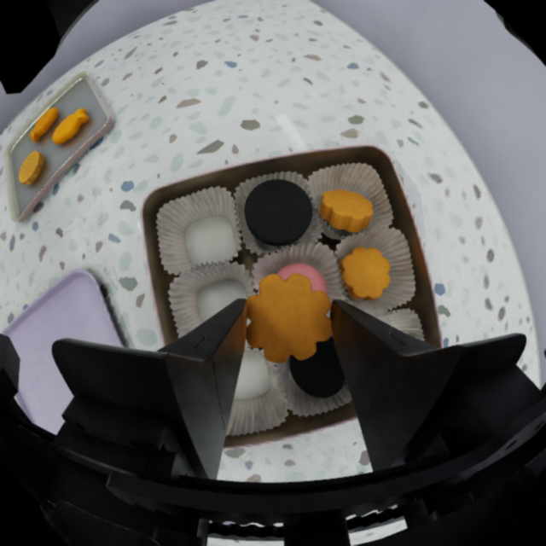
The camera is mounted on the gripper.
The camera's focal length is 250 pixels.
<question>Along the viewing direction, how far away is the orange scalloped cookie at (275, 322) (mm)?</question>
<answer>About 108 millimetres.</answer>
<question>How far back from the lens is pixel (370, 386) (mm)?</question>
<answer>About 70 millimetres.</answer>
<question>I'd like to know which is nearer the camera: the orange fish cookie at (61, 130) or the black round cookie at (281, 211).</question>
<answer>The black round cookie.</answer>
